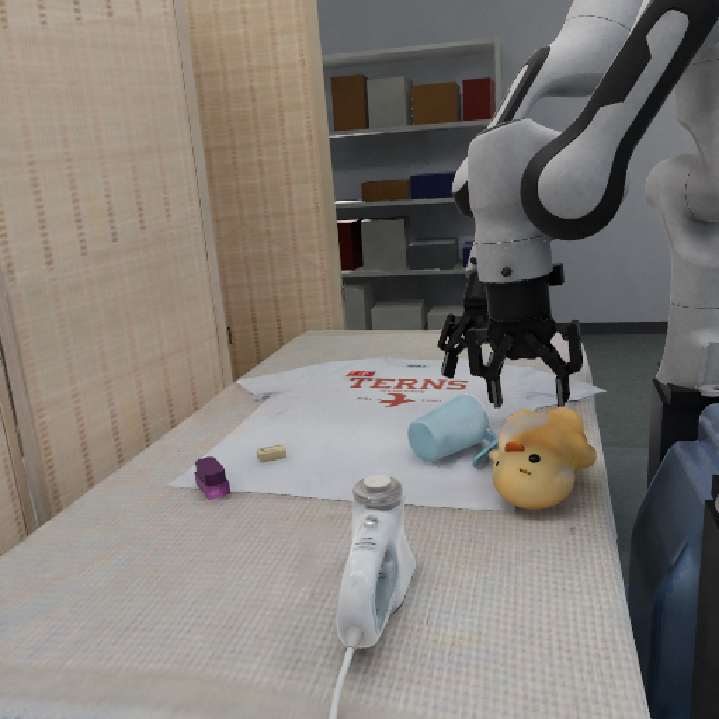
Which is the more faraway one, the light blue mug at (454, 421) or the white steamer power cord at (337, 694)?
light blue mug

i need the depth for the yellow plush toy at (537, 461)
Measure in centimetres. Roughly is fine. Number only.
86

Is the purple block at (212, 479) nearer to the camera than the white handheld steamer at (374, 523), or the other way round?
white handheld steamer

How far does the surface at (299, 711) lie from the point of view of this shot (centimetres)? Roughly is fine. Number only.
59

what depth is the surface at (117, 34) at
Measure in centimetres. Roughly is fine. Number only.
125

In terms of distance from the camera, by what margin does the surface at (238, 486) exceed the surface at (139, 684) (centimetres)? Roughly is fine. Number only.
37

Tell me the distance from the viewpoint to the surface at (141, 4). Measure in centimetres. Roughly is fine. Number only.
129

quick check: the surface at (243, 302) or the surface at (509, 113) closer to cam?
surface at (509, 113)

